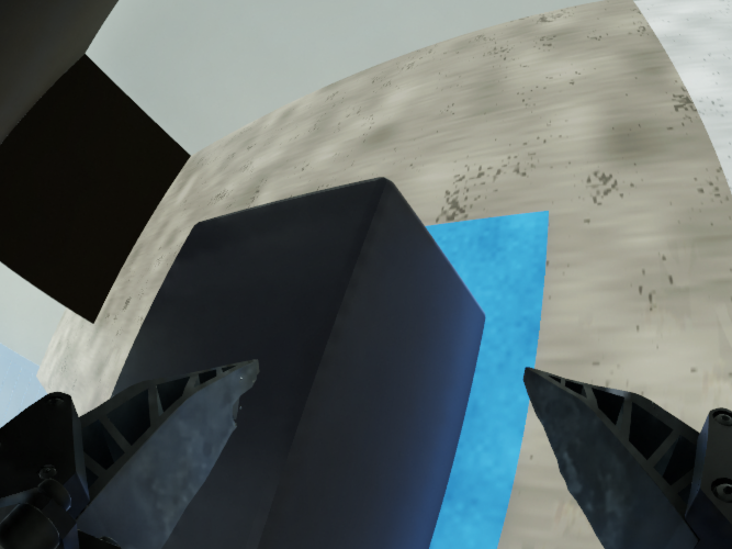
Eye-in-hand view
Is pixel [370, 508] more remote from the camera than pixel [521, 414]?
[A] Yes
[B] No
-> [B]
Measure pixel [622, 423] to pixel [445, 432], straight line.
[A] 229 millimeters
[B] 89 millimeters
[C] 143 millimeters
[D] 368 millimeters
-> [C]
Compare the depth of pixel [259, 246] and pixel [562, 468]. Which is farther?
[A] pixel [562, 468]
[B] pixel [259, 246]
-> [B]
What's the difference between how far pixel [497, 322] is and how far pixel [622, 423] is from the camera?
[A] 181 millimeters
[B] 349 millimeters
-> [A]
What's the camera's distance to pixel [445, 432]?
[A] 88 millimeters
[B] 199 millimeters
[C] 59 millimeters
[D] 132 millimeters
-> [B]
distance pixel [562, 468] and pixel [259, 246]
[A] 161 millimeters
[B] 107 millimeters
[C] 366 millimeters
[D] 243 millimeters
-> [A]
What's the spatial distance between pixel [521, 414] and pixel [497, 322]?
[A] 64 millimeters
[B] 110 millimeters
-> [A]
